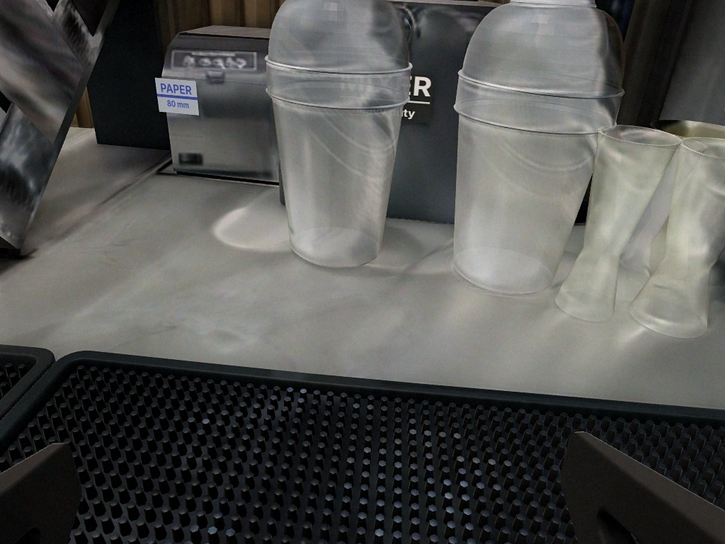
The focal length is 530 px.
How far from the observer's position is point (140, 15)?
1.760ft

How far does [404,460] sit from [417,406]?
0.03m

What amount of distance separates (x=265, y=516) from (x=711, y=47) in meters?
0.51

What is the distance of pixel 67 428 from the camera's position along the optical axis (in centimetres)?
22.6

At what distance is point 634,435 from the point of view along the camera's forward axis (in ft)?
0.78

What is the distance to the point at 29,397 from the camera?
23.3cm

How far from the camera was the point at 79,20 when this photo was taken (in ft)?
1.31

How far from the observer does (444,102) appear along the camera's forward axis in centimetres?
41.1

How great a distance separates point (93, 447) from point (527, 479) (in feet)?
0.58

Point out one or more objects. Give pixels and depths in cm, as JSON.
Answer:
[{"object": "clear shaker", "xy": [326, 95], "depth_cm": 30.1}, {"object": "small clear measuring cups", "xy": [699, 221], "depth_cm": 28.7}]

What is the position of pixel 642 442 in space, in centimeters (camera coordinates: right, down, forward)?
(12.3, 7.5, 23.3)

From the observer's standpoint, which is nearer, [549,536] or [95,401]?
[549,536]

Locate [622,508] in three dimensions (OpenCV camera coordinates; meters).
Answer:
(0.044, 0.040, 0.090)

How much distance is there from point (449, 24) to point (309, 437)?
12.35 inches

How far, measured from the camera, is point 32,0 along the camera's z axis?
346mm

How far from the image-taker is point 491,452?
8.59 inches

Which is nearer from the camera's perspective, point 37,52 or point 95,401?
point 95,401

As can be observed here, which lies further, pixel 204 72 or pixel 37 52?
pixel 204 72
